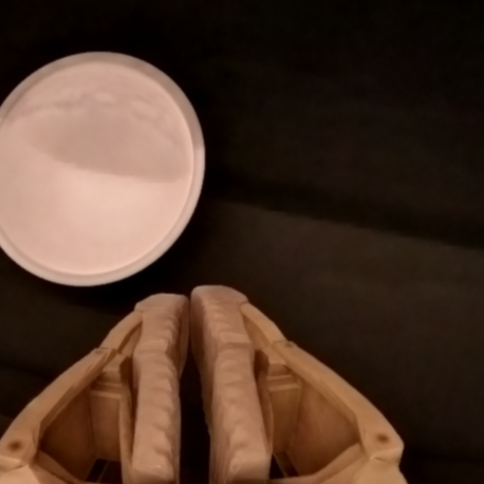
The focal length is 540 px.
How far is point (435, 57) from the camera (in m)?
0.329
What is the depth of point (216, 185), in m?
0.337
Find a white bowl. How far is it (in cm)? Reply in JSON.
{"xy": [67, 192], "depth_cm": 33.5}
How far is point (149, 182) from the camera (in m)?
0.330
